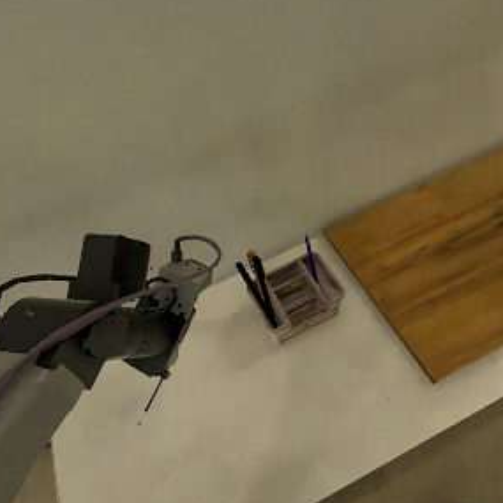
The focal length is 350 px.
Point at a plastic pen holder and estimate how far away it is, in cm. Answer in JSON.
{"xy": [290, 297], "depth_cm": 63.1}
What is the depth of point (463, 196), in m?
0.709
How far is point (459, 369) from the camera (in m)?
0.549
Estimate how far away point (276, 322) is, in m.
0.618
